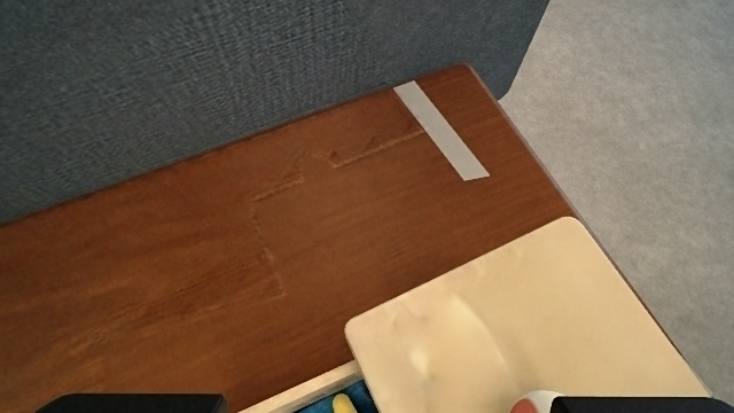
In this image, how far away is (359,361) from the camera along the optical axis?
0.726 feet

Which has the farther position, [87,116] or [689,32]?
[689,32]

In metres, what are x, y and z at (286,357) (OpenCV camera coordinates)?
(-0.058, 0.108, 0.318)

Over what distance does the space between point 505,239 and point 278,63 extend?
0.229m

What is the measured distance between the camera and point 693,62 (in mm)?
1330

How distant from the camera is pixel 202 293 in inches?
13.26

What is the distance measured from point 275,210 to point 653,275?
3.328 ft

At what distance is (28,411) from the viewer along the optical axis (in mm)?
300

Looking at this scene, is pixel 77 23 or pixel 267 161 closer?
pixel 77 23

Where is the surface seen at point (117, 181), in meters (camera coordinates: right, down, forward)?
(-0.217, -0.022, 0.388)

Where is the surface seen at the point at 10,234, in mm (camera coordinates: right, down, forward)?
(-284, 22, 355)

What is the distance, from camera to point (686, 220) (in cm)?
110.2

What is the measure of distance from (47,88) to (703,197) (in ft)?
4.453

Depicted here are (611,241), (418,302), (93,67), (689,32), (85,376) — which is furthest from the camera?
(689,32)

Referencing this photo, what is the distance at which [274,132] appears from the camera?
401 millimetres

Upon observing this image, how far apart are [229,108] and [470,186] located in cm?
21.3

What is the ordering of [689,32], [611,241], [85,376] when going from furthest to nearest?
1. [689,32]
2. [611,241]
3. [85,376]

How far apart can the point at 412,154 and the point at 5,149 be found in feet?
0.999

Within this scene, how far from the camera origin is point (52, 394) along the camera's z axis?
30.5cm

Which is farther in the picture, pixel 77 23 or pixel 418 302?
pixel 77 23

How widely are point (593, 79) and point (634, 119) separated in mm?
165

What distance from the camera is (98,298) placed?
1.095ft

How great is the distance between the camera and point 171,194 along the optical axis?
37.3 centimetres
